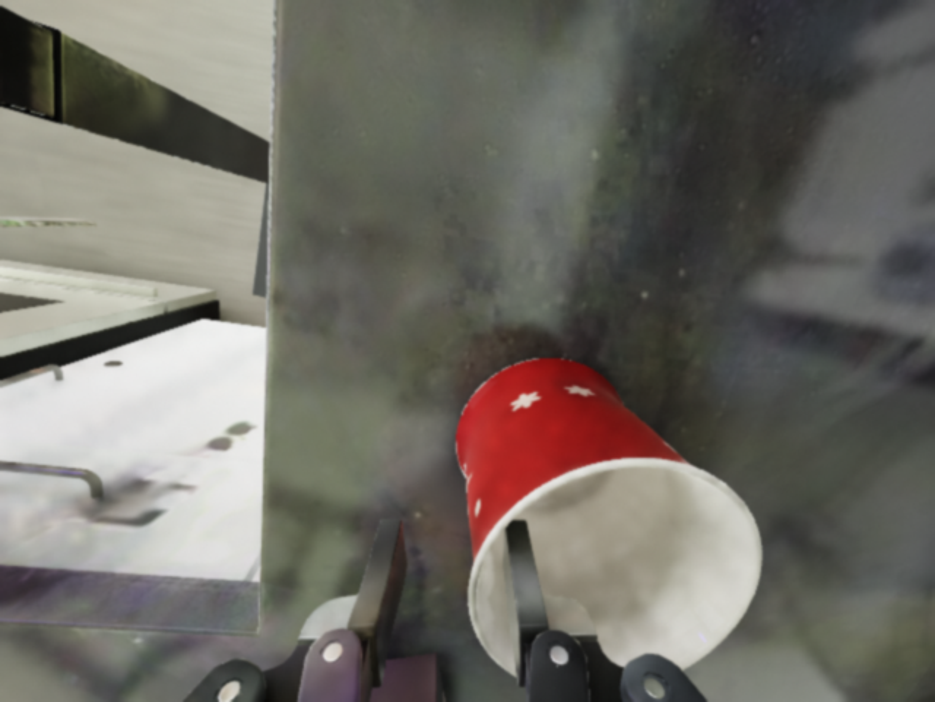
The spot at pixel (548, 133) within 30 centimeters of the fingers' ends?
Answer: Yes
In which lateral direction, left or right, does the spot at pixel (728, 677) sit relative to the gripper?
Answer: Right
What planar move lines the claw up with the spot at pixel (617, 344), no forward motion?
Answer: Right by 8.1 centimeters, then up by 4.7 centimeters
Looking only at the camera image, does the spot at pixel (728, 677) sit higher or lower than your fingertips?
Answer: Lower
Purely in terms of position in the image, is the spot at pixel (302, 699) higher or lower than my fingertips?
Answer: Lower
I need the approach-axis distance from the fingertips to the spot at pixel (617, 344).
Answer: 8.0 centimeters
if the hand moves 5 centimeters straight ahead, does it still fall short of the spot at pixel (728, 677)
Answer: Yes
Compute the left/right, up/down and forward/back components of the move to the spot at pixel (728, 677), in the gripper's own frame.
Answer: Right by 19.2 centimeters, then down by 20.4 centimeters, then forward by 8.3 centimeters
